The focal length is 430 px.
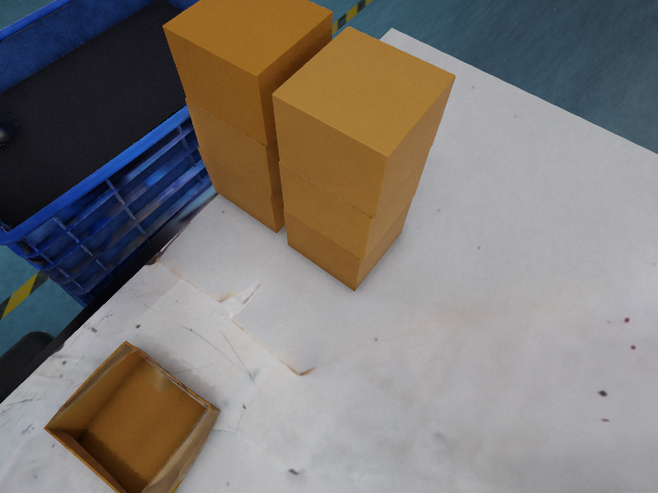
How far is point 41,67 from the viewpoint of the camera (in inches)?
30.25

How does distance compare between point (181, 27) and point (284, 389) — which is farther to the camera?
point (284, 389)

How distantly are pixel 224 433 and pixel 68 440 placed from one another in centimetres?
17.3

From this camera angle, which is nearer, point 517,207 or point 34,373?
point 34,373

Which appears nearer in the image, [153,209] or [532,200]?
[153,209]

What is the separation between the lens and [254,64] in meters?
0.421

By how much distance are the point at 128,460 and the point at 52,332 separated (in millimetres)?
1191

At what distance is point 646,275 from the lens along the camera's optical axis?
2.154 feet

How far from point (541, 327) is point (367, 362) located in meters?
0.255

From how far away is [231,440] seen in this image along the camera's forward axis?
0.533 m

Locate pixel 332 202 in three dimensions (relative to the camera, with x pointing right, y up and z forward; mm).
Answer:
(4, 49, 483)

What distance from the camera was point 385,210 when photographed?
0.487m

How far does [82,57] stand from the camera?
780 millimetres

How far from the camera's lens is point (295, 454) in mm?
526

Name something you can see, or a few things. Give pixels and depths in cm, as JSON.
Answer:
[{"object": "small brown carton", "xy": [118, 442], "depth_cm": 52.5}]

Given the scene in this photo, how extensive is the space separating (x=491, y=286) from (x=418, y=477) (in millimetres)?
285

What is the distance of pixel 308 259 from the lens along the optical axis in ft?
2.142

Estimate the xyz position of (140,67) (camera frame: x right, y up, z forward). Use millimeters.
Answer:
(-337, 320, 770)
